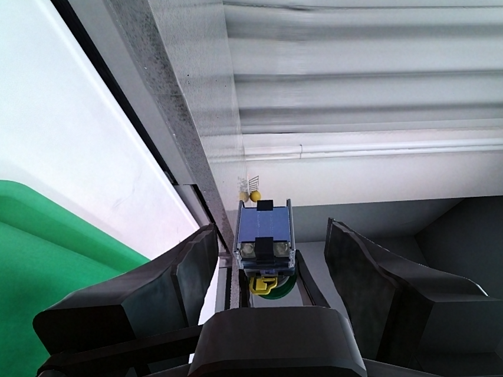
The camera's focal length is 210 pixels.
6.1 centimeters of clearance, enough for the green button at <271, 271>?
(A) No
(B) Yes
(B) Yes
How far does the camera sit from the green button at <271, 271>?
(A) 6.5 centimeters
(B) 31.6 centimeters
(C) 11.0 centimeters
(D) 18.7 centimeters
(C) 11.0 centimeters
